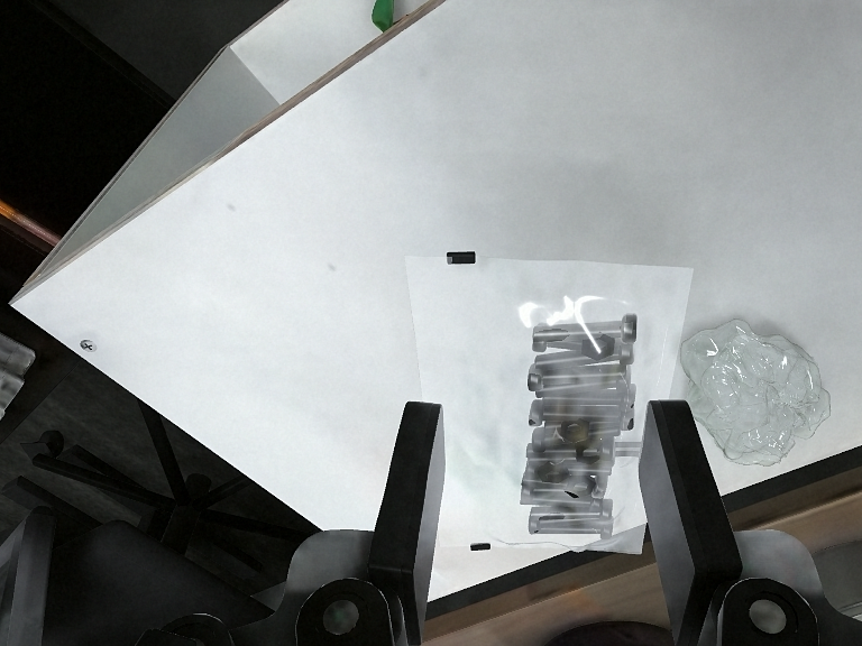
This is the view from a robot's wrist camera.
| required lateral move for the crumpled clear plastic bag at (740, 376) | right |
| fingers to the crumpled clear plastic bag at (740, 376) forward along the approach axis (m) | 0.13 |
